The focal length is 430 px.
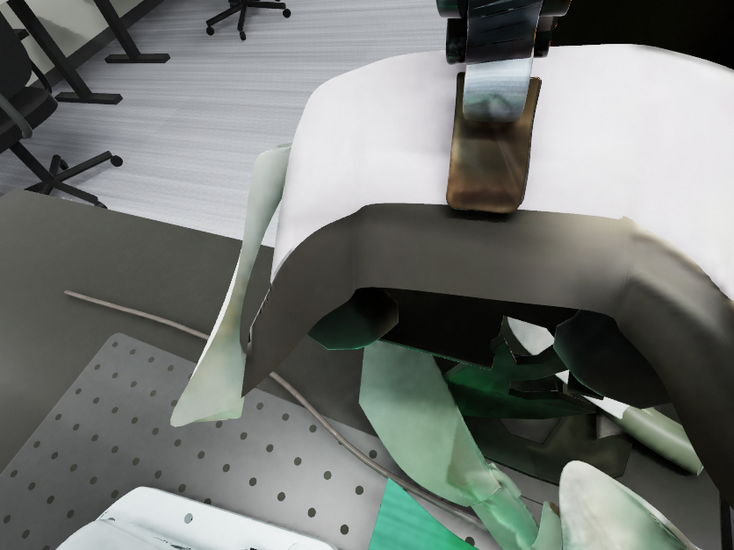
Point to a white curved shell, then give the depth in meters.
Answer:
[693,153], 0.127 meters

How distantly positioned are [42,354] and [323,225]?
1.450 feet

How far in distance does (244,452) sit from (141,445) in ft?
0.303

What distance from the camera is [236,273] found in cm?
16.4

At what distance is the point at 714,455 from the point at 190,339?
39.6 cm

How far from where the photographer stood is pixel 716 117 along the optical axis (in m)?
0.129

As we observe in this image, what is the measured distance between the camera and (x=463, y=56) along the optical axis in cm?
11.5

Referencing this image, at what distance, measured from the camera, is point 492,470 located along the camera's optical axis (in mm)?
236

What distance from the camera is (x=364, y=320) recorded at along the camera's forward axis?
17.9 centimetres

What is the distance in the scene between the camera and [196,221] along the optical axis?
1832 millimetres

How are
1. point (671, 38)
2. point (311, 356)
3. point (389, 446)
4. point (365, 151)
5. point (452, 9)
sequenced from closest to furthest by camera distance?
point (452, 9) < point (365, 151) < point (389, 446) < point (311, 356) < point (671, 38)

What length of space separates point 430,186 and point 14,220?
705 millimetres

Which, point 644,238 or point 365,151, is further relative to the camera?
point 365,151

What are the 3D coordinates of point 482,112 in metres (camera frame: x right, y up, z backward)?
(0.030, 0.043, -0.114)

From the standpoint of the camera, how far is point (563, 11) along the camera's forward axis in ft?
0.307

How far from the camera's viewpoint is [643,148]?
12.5 centimetres

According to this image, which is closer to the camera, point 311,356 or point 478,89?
point 478,89

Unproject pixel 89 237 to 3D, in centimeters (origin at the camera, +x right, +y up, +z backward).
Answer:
(-36.3, 5.0, -53.9)
